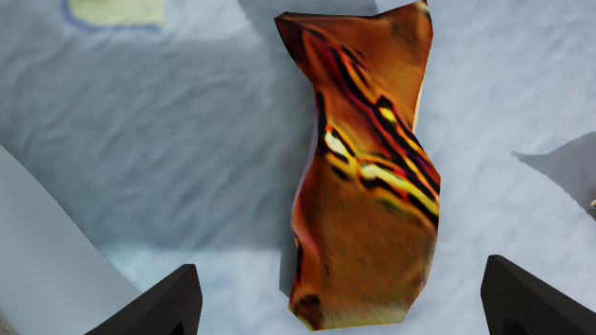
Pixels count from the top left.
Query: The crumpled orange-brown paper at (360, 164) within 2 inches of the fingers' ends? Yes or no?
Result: yes
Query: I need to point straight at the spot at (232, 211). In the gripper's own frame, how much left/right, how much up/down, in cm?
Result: Move the gripper 4.2 centimeters to the left and 1.6 centimeters down.
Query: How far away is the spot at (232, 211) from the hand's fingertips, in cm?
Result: 6.9 centimeters away.
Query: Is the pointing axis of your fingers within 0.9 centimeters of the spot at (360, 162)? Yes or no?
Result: no
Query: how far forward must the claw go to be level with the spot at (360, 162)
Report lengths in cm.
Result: 3.1 centimeters from the fingertips.
